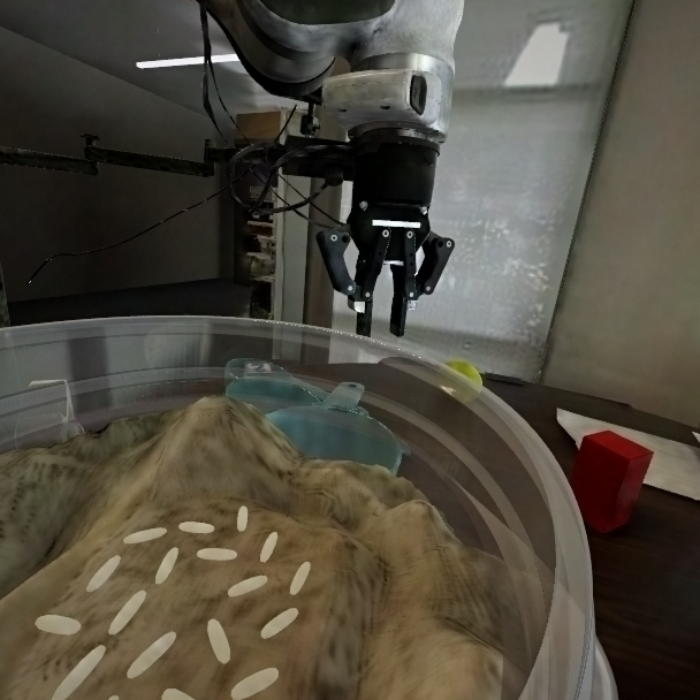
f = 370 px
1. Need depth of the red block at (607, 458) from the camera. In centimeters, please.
About 24.0 cm
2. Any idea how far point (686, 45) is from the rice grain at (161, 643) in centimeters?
About 185.8 cm
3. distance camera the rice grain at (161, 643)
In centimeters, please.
About 4.8 cm
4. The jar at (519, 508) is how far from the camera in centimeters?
About 4.3 cm
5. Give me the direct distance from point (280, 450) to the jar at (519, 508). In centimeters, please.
About 6.5 cm
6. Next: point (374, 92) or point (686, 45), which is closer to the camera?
Point (374, 92)
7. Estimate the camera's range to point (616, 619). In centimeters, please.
About 19.0 cm
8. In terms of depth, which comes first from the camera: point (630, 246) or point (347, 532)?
Point (347, 532)
